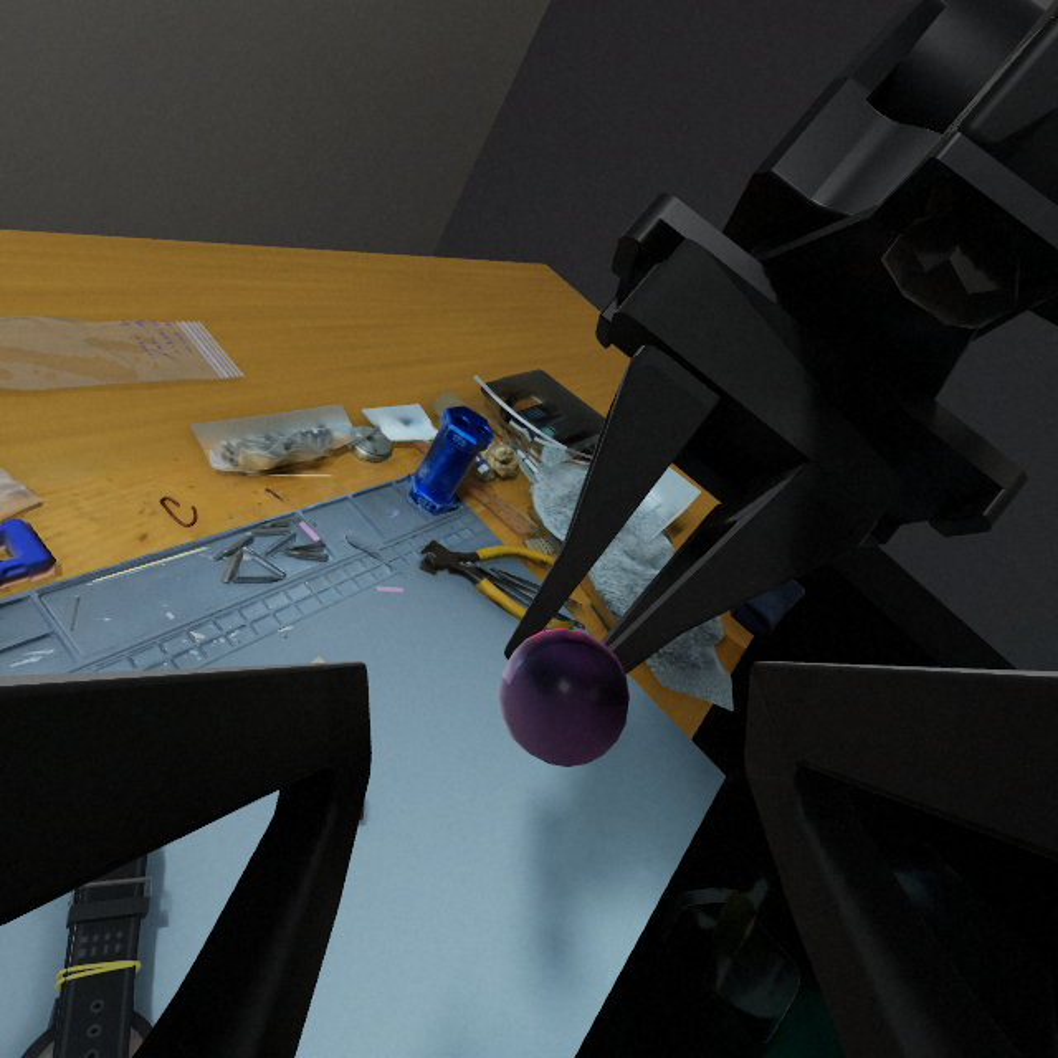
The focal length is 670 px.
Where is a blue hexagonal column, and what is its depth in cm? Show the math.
Pixel: (463, 440)
Opposite edges: (420, 509), (475, 411)
Size in pixels = sqrt((475 - 420)**2 + (509 - 411)**2) = 112 px
Actual size ~ 8.6 cm
Depth = focal length * actual size / size in pixels = 670 * 8.6 / 112 = 51.4 cm
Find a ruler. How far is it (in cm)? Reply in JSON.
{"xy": [468, 483], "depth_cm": 57.2}
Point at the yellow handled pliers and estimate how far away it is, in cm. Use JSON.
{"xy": [452, 561], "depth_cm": 48.0}
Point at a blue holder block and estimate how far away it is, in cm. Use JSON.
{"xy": [25, 561], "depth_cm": 32.1}
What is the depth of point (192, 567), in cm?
37.8
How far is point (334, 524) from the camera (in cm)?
45.8
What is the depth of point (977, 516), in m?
0.139
